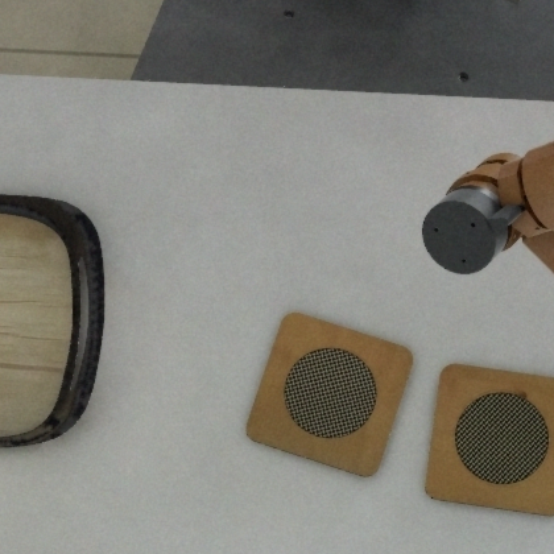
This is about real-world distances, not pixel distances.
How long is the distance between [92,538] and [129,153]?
43.2 cm

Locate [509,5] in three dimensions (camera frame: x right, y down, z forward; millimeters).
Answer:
(289, -336, 3826)

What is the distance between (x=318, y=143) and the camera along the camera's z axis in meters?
3.42

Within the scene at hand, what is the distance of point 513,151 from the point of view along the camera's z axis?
341.2cm

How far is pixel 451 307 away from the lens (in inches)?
132.58

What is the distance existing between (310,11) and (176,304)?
1.969 ft

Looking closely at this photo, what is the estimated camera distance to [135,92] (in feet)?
11.26

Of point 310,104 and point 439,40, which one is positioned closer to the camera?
point 310,104

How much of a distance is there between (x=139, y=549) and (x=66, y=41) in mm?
1129

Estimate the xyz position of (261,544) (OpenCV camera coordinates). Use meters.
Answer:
(-0.016, 0.285, 3.302)

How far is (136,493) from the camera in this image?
10.881 ft

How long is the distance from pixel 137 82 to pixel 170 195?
0.14 metres

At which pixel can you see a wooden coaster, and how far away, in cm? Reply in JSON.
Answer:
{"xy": [513, 459], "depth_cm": 331.7}

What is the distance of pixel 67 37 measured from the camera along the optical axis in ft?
13.91

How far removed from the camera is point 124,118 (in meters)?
3.42

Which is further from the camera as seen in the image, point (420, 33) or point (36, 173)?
point (420, 33)

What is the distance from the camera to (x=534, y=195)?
299.3 centimetres
